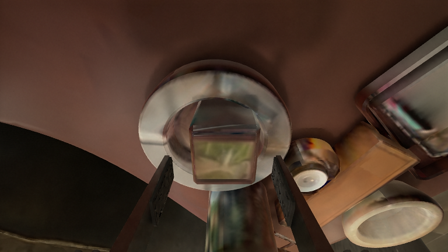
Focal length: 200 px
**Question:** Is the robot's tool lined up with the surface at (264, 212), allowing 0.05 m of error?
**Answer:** no

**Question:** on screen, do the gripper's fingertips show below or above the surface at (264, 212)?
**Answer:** above

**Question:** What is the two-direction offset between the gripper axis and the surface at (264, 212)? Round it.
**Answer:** right: 5 cm; down: 9 cm

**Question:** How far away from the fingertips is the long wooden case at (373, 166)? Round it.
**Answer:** approx. 17 cm

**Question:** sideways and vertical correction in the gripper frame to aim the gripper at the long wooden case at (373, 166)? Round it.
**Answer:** right: 17 cm; down: 3 cm

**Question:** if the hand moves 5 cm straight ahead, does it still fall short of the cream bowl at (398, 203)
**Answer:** no

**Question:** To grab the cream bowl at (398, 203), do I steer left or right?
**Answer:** right

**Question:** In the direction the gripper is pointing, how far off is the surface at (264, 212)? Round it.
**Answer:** approx. 4 cm

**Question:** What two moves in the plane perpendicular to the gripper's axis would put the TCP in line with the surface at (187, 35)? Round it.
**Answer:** left: 3 cm; up: 10 cm

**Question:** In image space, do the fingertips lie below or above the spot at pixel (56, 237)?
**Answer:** above

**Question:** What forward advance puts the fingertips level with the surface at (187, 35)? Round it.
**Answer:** approx. 6 cm

